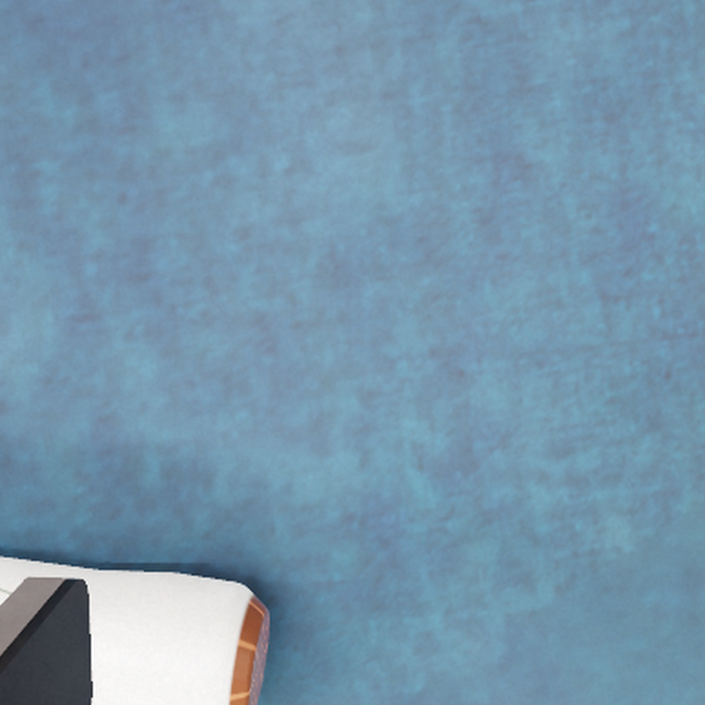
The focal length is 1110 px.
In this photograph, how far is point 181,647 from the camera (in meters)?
0.417

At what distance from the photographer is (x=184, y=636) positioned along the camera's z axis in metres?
0.419

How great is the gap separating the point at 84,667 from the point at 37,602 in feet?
0.052

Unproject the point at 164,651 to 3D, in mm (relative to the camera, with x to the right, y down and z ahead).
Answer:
(-70, 112, 417)

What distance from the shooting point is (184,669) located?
1.361ft

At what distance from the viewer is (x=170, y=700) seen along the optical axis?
0.416 metres

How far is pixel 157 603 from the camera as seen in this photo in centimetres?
42.7

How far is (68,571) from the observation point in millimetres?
446

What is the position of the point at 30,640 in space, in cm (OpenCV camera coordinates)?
(-3.6, 3.2, 12.5)

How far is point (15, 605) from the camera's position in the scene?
134mm

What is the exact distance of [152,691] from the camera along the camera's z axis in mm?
416

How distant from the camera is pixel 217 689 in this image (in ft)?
1.361

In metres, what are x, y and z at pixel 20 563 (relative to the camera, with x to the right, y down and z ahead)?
(-0.132, 0.085, 0.448)
